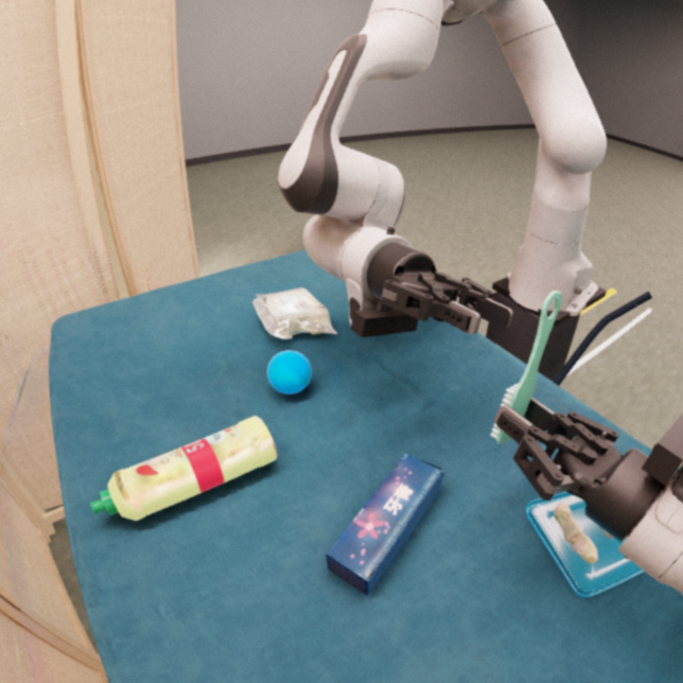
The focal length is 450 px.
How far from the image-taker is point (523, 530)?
1.523ft

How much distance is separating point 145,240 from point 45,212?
29.6cm

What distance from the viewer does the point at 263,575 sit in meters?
0.43

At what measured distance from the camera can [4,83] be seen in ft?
2.03

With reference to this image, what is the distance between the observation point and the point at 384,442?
586 mm

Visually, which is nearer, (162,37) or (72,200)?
(72,200)

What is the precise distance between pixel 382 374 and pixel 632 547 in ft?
1.49

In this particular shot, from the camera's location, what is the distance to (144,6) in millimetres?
849

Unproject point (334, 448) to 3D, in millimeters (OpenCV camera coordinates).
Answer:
(-9, 138, 579)

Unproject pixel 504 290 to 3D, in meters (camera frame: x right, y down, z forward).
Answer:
(0.331, -0.099, 0.879)

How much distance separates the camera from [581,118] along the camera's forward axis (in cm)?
56.3

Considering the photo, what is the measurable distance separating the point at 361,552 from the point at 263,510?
135mm

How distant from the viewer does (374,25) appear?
20.02 inches

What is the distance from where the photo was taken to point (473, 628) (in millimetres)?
377

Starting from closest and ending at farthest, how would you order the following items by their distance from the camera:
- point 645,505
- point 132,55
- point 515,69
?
point 645,505 < point 515,69 < point 132,55

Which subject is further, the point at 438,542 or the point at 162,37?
the point at 162,37

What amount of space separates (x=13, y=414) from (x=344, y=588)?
0.98 m
